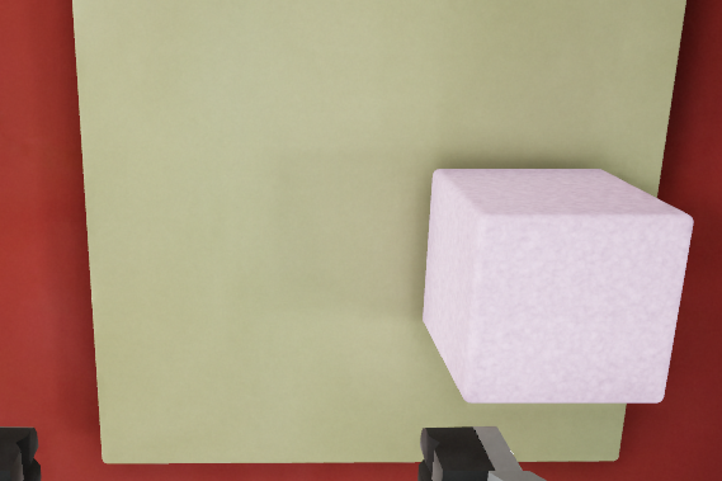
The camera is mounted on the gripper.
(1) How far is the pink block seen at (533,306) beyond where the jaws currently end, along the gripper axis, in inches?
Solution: Roughly 2.4 inches.
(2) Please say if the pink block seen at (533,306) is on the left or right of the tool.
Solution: The pink block seen at (533,306)? right.
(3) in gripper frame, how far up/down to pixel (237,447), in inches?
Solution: Shift 3.1 inches down.
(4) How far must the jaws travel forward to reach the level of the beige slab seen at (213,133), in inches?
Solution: It's 4.7 inches.
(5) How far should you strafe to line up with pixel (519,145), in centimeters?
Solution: Approximately 9.7 centimeters to the right.
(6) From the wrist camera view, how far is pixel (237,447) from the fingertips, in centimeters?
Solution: Approximately 14.3 centimeters.
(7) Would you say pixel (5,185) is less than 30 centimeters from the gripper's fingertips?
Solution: Yes
